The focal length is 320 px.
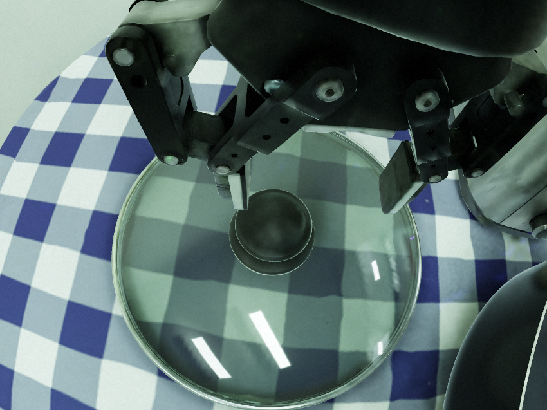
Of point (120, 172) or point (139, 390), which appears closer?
point (139, 390)

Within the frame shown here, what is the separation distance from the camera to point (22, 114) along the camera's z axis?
287 mm

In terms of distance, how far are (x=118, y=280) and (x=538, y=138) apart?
331 millimetres

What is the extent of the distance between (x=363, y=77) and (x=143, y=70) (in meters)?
0.06

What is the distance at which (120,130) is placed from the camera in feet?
0.93

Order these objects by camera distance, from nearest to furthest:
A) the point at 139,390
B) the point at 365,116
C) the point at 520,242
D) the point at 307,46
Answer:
the point at 307,46
the point at 365,116
the point at 139,390
the point at 520,242

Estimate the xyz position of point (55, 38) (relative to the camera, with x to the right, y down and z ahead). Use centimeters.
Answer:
(-38.3, -29.0, 40.9)

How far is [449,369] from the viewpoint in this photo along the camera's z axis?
0.686ft

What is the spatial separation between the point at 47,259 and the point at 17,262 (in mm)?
38

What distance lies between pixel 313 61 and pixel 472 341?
22.0 cm

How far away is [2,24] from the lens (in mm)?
325

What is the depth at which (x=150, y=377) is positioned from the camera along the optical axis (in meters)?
0.20

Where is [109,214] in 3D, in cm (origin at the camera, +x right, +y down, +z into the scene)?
(-14.0, 0.9, 24.6)

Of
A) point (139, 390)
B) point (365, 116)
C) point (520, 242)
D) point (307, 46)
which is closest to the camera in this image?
point (307, 46)

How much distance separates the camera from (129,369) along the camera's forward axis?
19.7 cm

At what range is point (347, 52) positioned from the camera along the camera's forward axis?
0.07m

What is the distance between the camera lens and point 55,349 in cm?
19.4

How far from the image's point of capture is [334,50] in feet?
0.22

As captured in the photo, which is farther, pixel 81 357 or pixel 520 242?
pixel 520 242

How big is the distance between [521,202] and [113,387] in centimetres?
35.9

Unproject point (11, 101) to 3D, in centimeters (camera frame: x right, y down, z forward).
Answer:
(-52.3, -20.3, 45.5)

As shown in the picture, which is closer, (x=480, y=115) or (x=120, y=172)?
(x=480, y=115)

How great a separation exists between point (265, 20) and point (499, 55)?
47mm
